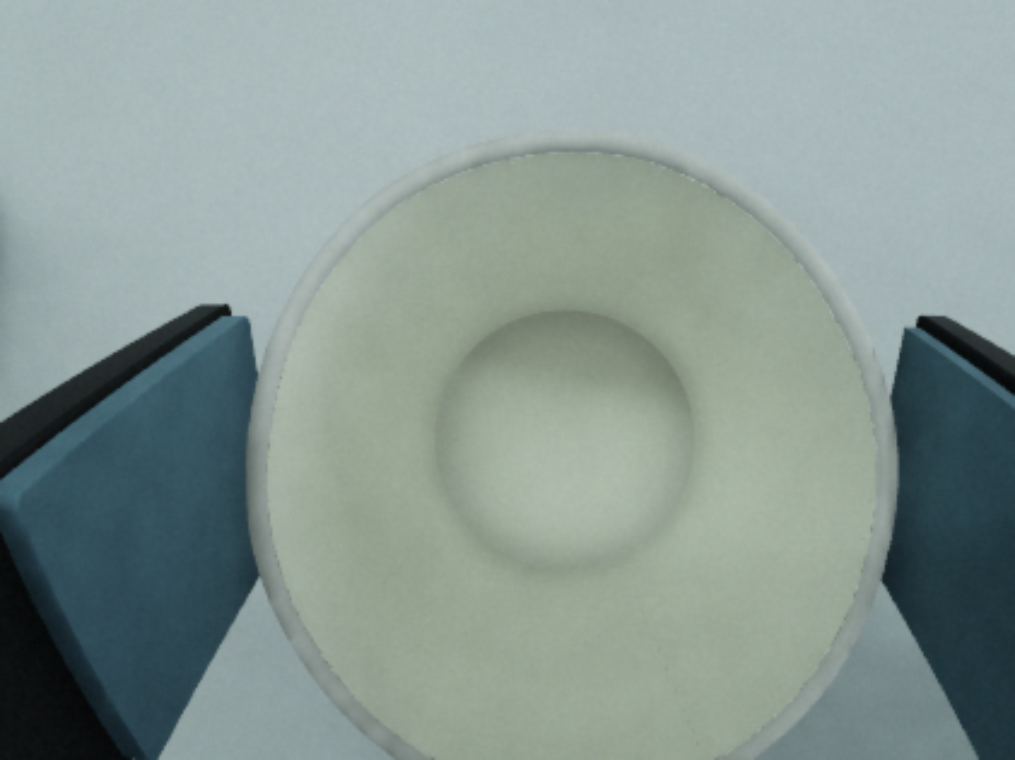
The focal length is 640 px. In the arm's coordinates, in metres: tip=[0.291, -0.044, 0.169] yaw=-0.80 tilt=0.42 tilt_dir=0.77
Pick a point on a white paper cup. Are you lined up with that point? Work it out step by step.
White paper cup: pixel (623, 411)
Spot straight below the gripper: (565, 415)
Offset right in the picture ≈ 0.013 m
Offset up in the picture ≈ 0.002 m
Picture right, in the arm's axes = (cos(yaw), sin(yaw)) = (cos(-0.80), sin(-0.80)) = (0.697, -0.717)
Picture up, in the arm's axes = (-sin(yaw), cos(yaw)) = (0.717, 0.697)
Move = offset right * picture right + offset up * picture up = 0.013 * (0.697, -0.717) + 0.002 * (0.717, 0.697) = (0.010, -0.008) m
Target = tip + move = (0.291, -0.044) + (0.010, -0.008) = (0.301, -0.052) m
Length of the move = sqrt(0.010^2 + (-0.008)^2) = 0.013 m
Lined up (within 0.02 m)? 0.013 < 0.02, so yes
